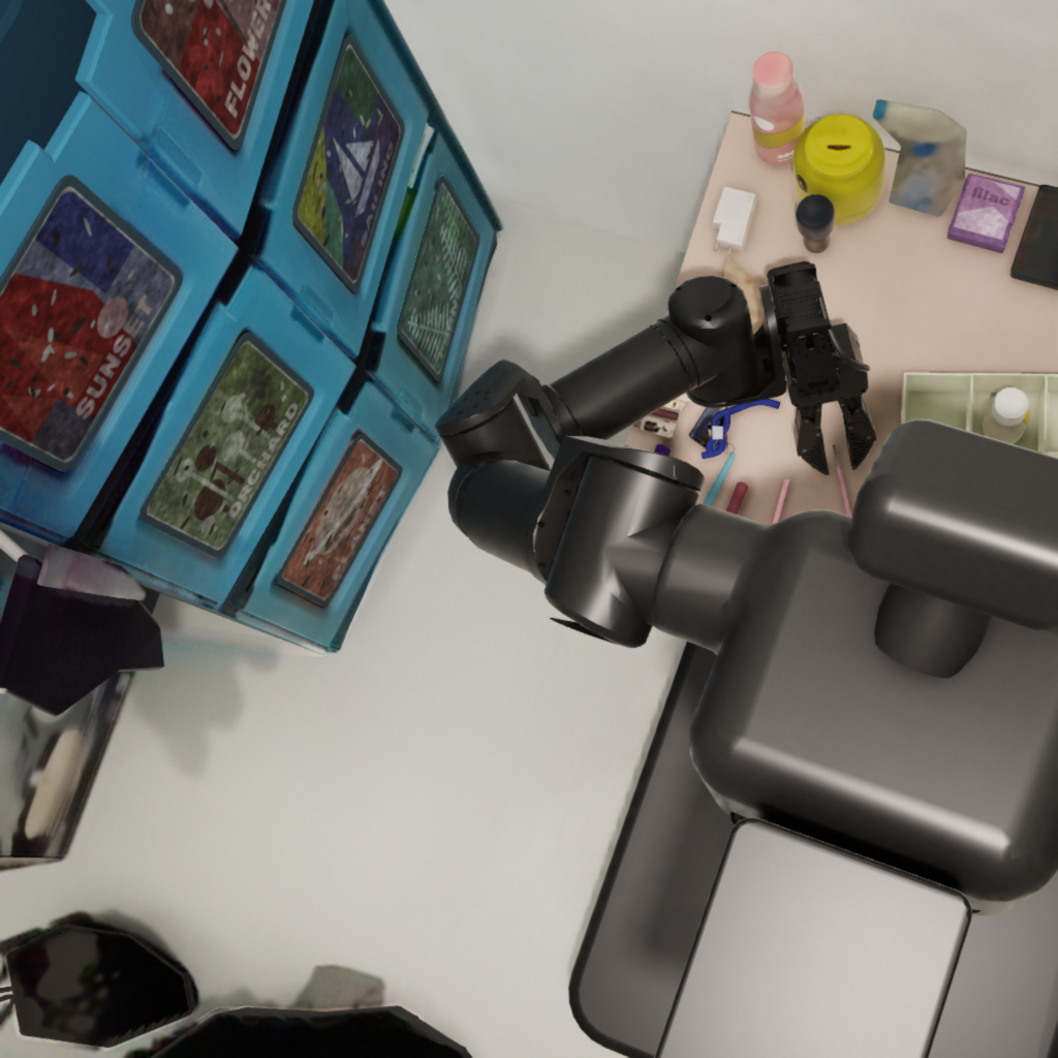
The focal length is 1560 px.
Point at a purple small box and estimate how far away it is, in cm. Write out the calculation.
Position in the image: (975, 221)
Edge pixels: (974, 245), (996, 179)
Size in the image = √((996 - 974)² + (245 - 179)²) = 70 px
Physical size ≈ 7.8 cm
Depth = focal length × physical size / size in the image = 1560 × 7.8 / 70 = 173.8 cm
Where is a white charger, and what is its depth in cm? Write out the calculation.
Position in the image: (734, 222)
Edge pixels: (724, 246), (740, 190)
Size in the image = √((740 - 724)² + (246 - 190)²) = 58 px
Physical size ≈ 6.7 cm
Depth = focal length × physical size / size in the image = 1560 × 6.7 / 58 = 180.2 cm
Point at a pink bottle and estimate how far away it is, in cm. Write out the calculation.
Position in the image: (770, 113)
Edge pixels: (750, 112), (803, 105)
Size in the image = √((803 - 750)² + (112 - 105)²) = 53 px
Physical size ≈ 5.9 cm
Depth = focal length × physical size / size in the image = 1560 × 5.9 / 53 = 173.7 cm
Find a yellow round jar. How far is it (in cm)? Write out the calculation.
Position in the image: (836, 145)
Edge pixels: (838, 113), (838, 224)
Size in the image = 224 - 113 = 111 px
Physical size ≈ 13.1 cm
Depth = focal length × physical size / size in the image = 1560 × 13.1 / 111 = 184.1 cm
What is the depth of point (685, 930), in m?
1.94
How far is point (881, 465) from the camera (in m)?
0.98
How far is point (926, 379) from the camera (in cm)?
169.5
